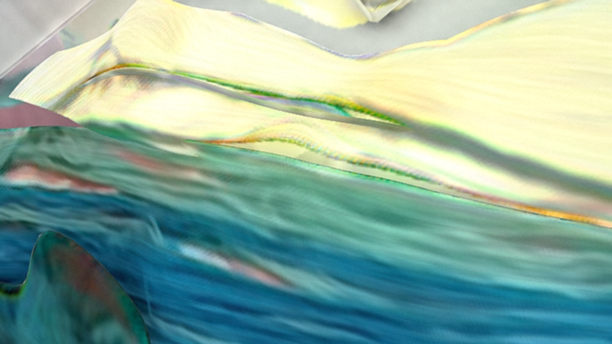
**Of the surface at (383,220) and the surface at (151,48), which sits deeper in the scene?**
The surface at (151,48)

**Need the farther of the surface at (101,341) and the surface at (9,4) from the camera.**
The surface at (9,4)

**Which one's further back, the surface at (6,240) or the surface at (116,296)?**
The surface at (6,240)

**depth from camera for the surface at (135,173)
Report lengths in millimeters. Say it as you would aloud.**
One hundred seventy-six millimetres

